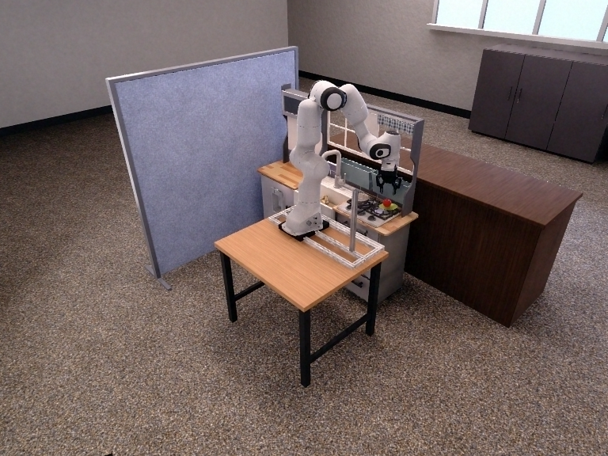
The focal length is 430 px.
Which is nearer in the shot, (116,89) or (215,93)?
(116,89)

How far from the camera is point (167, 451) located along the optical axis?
1801 millimetres

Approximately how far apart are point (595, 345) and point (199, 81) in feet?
8.341

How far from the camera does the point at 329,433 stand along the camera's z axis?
73.25 inches

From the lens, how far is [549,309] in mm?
2483

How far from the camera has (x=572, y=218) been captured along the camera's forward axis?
10.896ft

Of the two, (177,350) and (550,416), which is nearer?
(550,416)

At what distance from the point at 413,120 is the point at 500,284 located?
38.75 inches

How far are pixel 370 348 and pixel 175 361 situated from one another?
1.005 m

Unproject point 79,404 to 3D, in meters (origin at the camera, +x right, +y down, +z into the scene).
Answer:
(-1.033, 0.814, 1.995)

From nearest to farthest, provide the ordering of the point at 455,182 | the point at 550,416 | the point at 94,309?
the point at 550,416, the point at 455,182, the point at 94,309

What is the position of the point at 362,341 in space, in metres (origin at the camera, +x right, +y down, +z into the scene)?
(0.313, 0.602, 2.298)

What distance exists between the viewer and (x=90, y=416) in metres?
1.946

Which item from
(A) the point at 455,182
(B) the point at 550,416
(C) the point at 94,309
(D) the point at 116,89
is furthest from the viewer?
(C) the point at 94,309

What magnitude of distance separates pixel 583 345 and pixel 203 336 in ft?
6.560

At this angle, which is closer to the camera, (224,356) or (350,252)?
(350,252)

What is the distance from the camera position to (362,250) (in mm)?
2090

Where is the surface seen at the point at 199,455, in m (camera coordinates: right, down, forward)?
(-0.432, 0.938, 1.785)

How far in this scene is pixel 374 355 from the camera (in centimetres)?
221.6

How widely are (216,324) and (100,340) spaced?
614 millimetres

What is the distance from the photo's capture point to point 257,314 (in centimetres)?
248.1

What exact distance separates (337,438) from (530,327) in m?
1.267

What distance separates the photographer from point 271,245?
2.140m
